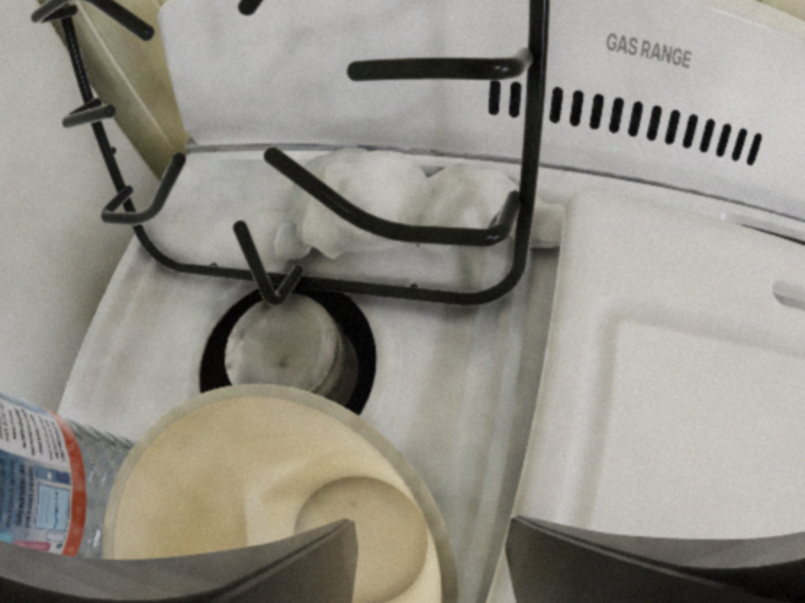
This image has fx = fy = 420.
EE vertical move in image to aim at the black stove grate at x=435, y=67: up
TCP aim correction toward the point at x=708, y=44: right 5.6 inches / up 5.9 inches
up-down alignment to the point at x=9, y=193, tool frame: up 3.3 inches
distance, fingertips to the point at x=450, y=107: 7.9 inches
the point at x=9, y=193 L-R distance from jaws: left 10.2 inches
